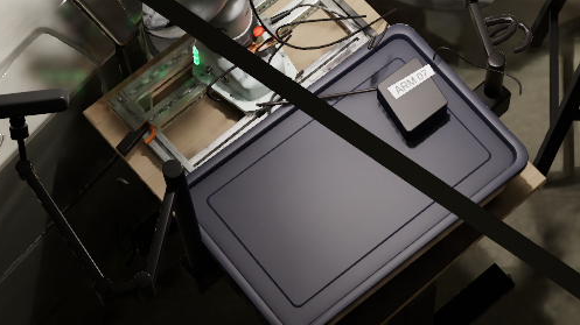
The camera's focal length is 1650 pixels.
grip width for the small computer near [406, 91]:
0.11m.
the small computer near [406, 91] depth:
3.13m.
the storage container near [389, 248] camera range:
3.04m.
